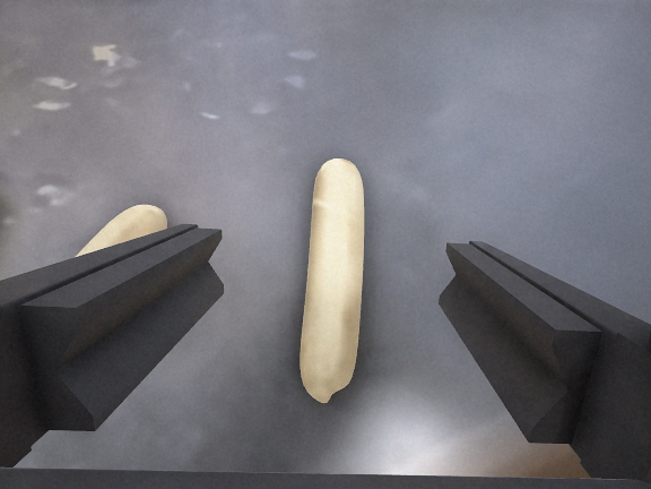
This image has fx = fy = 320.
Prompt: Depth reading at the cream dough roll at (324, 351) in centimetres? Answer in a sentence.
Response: In this image, the depth of the cream dough roll at (324, 351) is roughly 13.2 cm.

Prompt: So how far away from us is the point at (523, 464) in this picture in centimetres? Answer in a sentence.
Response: Relative to the camera, the point at (523, 464) sits at a depth of 13.3 cm.

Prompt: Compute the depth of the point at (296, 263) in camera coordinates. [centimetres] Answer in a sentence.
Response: From the viewpoint of this photo, the point at (296, 263) is 16.9 cm away.

